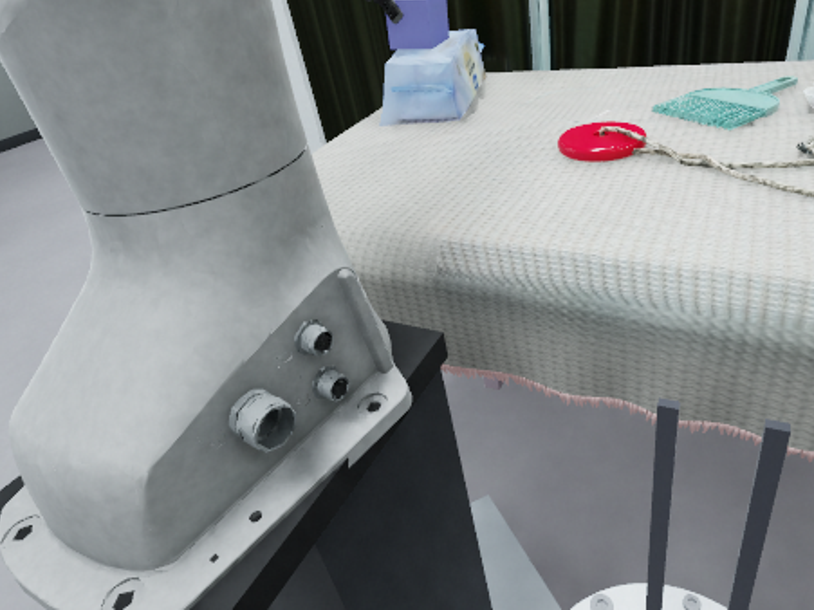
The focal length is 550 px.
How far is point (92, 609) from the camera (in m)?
0.223
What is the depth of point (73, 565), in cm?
24.1
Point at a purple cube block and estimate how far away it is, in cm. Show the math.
Pixel: (425, 20)
Endpoints: (386, 22), (447, 19)
Apparent span = sqrt((447 - 386)**2 + (22 - 19)**2) = 61 px
Actual span ~ 9.6 cm
Distance from the camera = focal length * actual span / apparent span = 550 * 9.6 / 61 = 86.6 cm
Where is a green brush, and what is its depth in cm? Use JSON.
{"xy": [740, 112], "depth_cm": 63.3}
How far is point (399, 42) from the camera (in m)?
0.849
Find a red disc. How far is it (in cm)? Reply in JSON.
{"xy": [569, 143], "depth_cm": 61.2}
